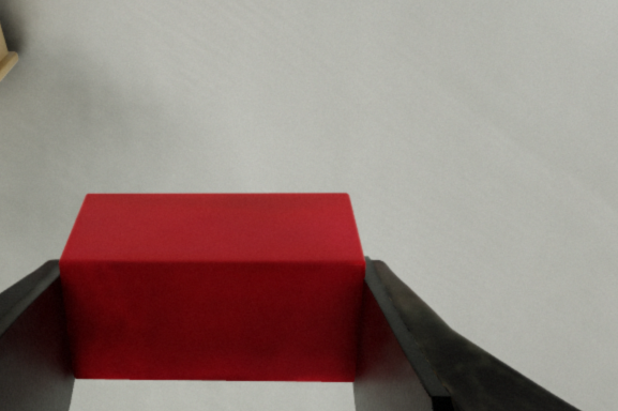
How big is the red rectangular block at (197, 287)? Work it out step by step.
Physical size ≈ 4.9 cm
Edges: (62, 287), (363, 287)
Size in the image = 363 - 62 = 301 px
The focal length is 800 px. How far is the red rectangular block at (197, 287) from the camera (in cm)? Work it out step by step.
Depth = focal length * physical size / size in the image = 800 * 4.9 / 301 = 13.0 cm
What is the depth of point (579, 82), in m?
0.256
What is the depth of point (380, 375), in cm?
11.6
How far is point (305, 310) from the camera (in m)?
0.133
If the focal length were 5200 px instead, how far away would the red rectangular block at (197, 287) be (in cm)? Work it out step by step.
Depth = focal length * physical size / size in the image = 5200 * 4.9 / 301 = 84.7 cm
